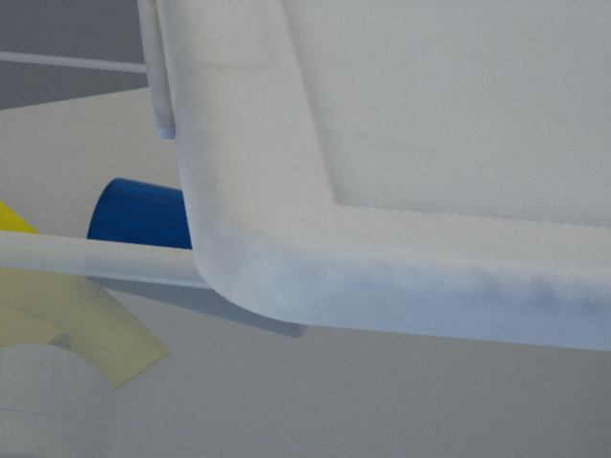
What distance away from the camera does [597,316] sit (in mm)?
401

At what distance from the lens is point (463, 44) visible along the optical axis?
1.609 ft

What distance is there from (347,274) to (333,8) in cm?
11.8

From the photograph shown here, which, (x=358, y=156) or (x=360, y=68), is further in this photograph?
(x=360, y=68)

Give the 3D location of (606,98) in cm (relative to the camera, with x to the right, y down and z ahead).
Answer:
(6.3, -2.7, 47.8)

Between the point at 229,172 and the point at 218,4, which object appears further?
the point at 218,4

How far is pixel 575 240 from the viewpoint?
41.0cm

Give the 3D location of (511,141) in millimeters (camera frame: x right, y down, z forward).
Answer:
(41, -17, 453)

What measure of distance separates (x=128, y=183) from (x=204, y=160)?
0.665 feet

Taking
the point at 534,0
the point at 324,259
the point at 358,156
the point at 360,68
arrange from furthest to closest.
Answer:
the point at 534,0, the point at 360,68, the point at 358,156, the point at 324,259

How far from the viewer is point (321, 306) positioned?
0.394 meters

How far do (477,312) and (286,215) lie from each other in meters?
0.037

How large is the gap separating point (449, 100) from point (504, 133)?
1.5 centimetres

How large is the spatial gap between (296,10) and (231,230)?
0.108 meters

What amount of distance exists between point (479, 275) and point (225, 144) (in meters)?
0.056

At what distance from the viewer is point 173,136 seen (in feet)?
1.462

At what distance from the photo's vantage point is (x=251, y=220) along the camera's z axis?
1.303ft

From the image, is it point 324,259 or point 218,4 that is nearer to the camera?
point 324,259

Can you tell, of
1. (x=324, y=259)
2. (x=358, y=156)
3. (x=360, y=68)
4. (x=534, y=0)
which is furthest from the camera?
(x=534, y=0)

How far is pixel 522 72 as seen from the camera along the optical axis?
483 mm

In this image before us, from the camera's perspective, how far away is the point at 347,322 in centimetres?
39.6

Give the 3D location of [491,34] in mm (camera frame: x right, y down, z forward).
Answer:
(40, -42, 497)

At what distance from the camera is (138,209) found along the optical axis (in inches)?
23.93
